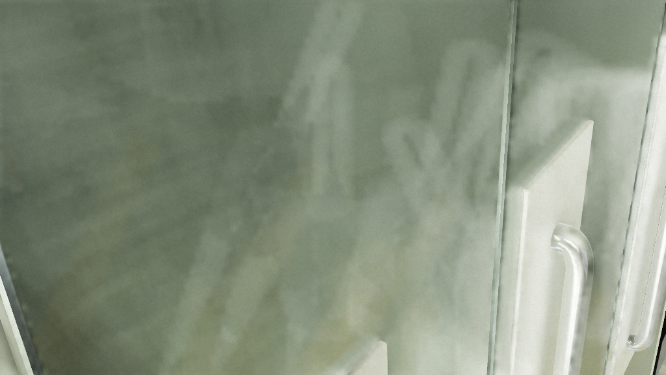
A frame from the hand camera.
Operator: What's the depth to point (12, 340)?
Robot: ~7.5 cm
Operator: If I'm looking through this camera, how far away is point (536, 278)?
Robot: ~22.3 cm
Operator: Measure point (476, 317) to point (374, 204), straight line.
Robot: ~7.6 cm
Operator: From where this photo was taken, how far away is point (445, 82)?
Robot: ~14.1 cm
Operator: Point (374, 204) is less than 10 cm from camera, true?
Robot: no
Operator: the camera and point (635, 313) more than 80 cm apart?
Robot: no
